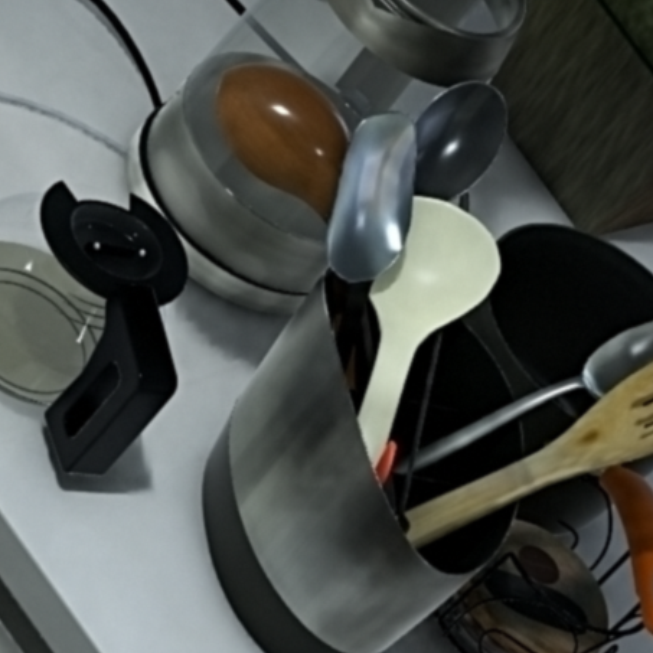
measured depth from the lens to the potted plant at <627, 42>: 2.4 metres
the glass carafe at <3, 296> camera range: 2.0 metres
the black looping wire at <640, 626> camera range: 2.1 metres
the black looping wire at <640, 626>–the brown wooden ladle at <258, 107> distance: 0.4 metres
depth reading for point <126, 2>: 2.3 metres
